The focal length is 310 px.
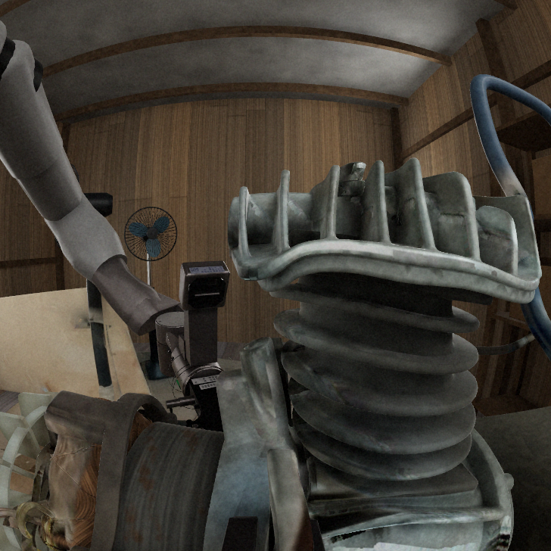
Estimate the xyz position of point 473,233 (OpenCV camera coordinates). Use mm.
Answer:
(56, -13, 75)

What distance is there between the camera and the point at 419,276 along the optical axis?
0.073 m

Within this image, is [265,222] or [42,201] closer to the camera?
[265,222]

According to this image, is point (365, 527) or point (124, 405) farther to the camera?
point (124, 405)

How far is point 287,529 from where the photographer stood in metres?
0.053

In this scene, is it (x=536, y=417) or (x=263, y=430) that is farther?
(x=536, y=417)

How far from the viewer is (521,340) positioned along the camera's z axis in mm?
230

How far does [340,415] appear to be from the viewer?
108 millimetres

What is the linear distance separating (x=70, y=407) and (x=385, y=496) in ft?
0.508

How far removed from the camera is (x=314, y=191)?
111 mm

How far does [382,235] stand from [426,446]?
2.86 inches

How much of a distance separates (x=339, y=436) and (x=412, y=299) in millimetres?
53

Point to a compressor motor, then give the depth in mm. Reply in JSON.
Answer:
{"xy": [437, 244], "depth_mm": 91}

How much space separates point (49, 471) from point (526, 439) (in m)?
0.539

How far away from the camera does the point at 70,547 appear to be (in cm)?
7.7

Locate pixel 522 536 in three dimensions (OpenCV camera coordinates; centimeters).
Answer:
(23.8, 23.3, 14.2)

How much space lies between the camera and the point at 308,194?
4.57 inches

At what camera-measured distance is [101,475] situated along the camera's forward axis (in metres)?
0.099
